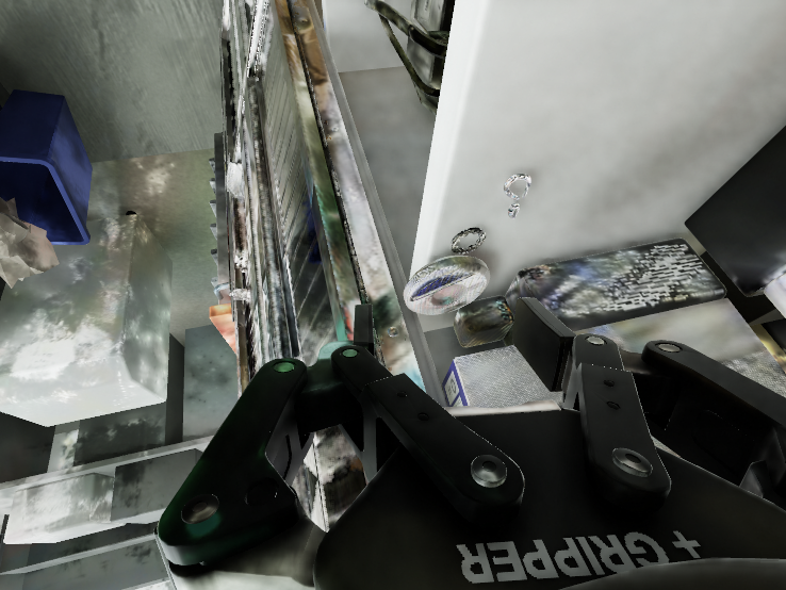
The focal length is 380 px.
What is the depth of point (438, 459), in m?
0.070
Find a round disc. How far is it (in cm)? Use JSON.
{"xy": [435, 280], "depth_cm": 17.7}
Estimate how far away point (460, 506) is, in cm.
6.5
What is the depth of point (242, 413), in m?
0.089
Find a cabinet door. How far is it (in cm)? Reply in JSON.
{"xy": [269, 229], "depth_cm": 43.9}
